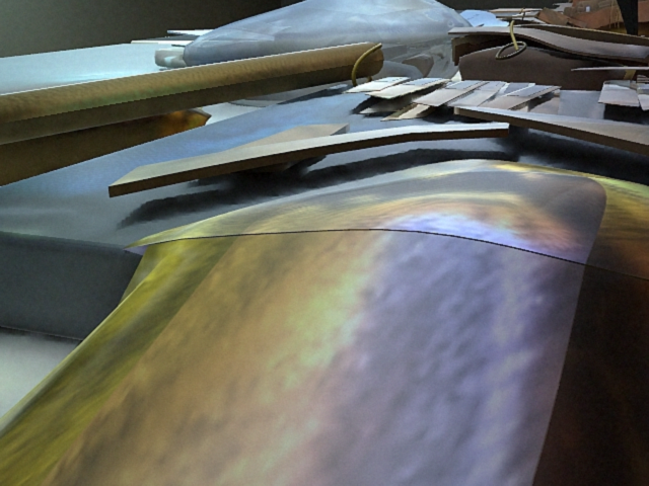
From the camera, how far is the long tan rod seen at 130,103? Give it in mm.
353 millimeters
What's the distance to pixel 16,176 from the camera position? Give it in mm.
354 millimeters
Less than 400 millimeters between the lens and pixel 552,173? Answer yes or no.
Yes
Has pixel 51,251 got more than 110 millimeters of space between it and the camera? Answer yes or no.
Yes
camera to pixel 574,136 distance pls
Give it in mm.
248 millimeters
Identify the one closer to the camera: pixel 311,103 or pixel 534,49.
Pixel 311,103
